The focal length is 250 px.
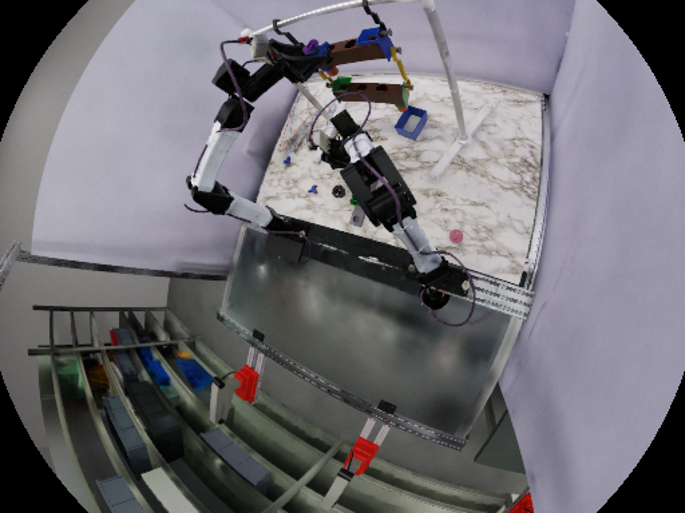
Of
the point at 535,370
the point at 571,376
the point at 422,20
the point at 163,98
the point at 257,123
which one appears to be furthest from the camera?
the point at 257,123

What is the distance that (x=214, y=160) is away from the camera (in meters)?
0.530

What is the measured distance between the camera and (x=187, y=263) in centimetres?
92.8

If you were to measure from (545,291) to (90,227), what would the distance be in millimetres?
1407

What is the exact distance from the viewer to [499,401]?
1.166 m

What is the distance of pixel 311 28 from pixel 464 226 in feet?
3.142

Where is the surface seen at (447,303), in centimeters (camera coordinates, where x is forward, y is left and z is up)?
(70.2, -32.0, -14.5)

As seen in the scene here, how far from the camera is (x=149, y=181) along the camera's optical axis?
0.682m

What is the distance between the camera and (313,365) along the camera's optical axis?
34.71 inches

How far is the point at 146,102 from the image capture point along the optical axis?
0.553 m

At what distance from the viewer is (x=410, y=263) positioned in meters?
0.751

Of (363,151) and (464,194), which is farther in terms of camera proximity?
(464,194)

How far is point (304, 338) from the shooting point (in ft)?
2.986

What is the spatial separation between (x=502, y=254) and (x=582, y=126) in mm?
446

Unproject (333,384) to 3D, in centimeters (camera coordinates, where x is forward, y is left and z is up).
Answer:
(84.1, 3.2, -47.5)

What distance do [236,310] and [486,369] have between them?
3.483ft

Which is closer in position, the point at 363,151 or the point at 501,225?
the point at 363,151
